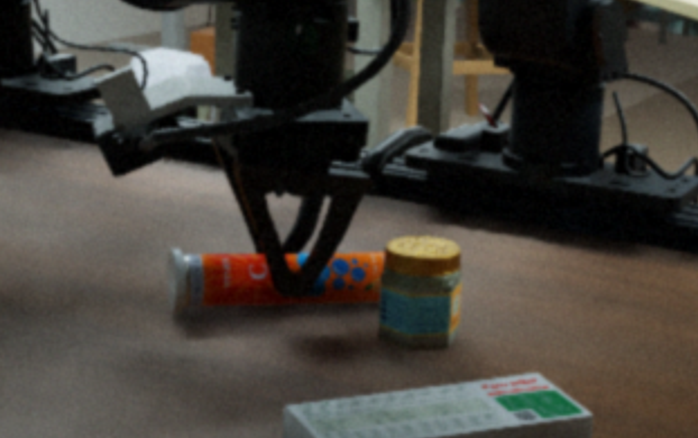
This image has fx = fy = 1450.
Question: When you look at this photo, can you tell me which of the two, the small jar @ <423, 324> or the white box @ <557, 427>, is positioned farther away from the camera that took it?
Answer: The small jar

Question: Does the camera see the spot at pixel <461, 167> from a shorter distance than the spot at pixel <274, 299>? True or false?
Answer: False

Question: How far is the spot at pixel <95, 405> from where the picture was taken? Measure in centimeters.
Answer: About 66.4 cm

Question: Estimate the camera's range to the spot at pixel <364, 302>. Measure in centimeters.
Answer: About 80.9 cm

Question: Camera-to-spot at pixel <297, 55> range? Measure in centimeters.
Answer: About 73.6 cm

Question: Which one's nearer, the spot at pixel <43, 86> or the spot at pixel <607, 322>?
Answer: The spot at pixel <607, 322>

